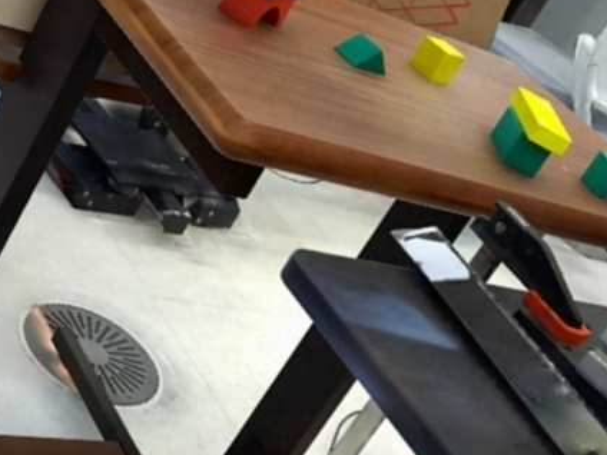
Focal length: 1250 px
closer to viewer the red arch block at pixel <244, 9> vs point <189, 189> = red arch block at pixel <244, 9>
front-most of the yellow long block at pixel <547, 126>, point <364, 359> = point <364, 359>
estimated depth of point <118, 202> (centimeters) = 229
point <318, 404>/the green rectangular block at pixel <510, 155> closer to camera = green rectangular block at pixel <510, 155>
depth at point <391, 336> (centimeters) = 68
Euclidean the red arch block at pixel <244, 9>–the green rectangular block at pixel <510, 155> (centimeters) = 24
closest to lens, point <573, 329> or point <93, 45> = point <573, 329>
